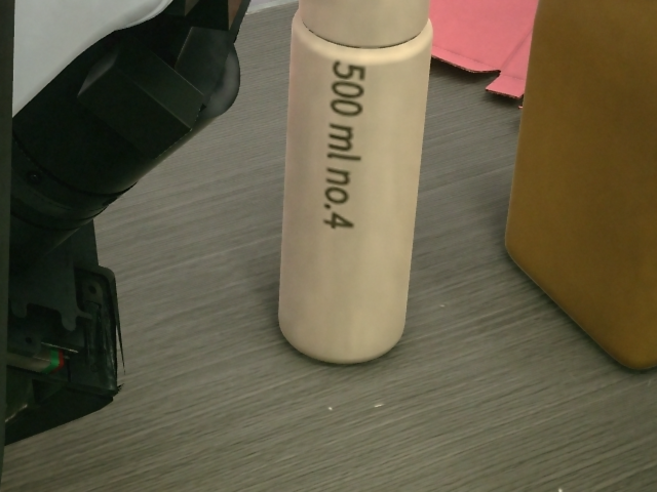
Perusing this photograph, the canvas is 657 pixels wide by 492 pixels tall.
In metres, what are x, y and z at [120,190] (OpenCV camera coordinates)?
(-0.065, -0.018, 0.599)

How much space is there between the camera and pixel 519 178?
90.6 centimetres

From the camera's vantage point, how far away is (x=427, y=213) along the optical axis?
0.968 meters

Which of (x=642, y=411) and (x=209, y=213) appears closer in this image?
(x=642, y=411)

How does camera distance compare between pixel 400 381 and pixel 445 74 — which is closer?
pixel 400 381

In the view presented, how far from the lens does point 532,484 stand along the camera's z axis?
2.669 feet

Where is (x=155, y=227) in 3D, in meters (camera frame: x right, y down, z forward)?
(-0.086, -0.009, 0.947)

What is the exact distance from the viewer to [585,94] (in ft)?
2.750

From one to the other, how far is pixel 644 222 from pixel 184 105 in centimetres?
33.1

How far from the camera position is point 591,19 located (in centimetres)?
82.3

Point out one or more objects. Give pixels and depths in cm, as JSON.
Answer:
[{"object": "cream bottle", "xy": [376, 159], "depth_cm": 79.9}]

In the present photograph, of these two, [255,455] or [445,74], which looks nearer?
[255,455]

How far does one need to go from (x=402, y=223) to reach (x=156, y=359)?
13.1 centimetres

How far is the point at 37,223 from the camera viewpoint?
1.973 ft

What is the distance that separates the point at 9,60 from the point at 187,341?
1.812 feet

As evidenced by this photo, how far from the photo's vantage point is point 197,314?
89.4 centimetres

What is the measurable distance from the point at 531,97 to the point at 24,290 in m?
0.325

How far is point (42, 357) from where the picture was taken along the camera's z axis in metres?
0.639
